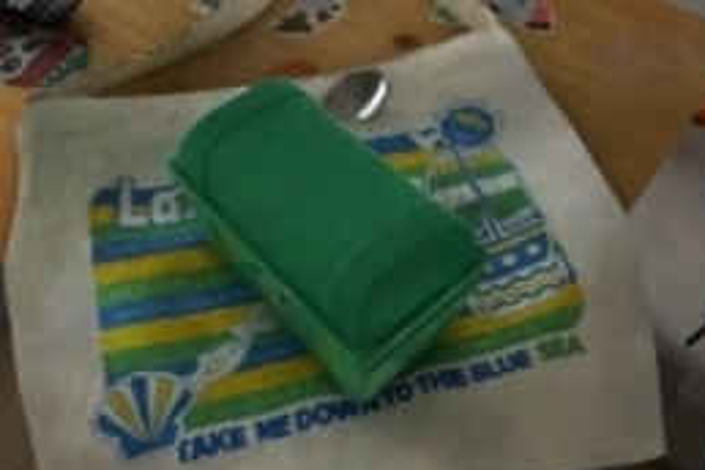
1. From this photo, how wide is the green box?
146 millimetres
2. If you measured straight from the tote bag located at (110,356) to the spoon located at (353,99) with a ruler, what would you get?
228 millimetres
